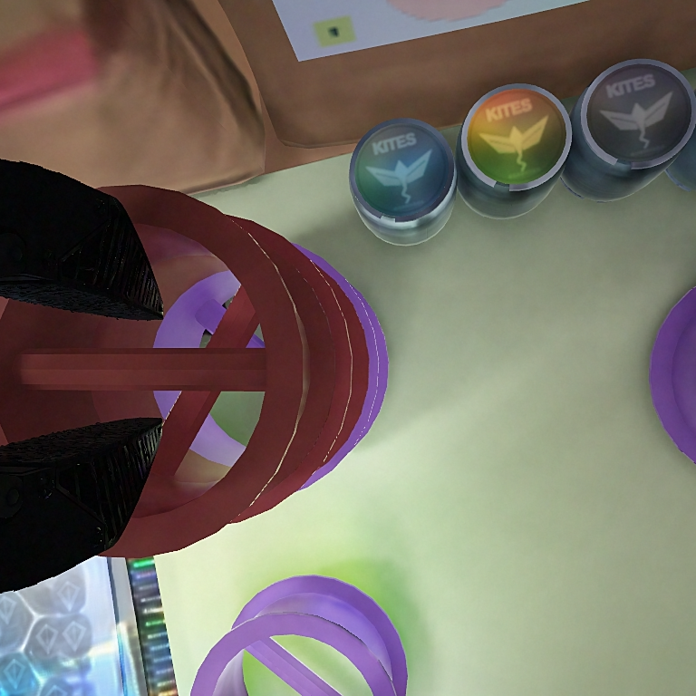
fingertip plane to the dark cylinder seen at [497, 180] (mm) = 117
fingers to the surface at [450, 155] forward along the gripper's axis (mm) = 117
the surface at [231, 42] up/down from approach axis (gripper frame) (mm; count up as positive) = 179
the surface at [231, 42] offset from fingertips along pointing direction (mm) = 121
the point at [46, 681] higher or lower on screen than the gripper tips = lower
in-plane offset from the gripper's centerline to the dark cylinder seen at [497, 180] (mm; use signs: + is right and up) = 126, 94
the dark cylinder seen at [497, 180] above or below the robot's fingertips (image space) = above
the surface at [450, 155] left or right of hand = right
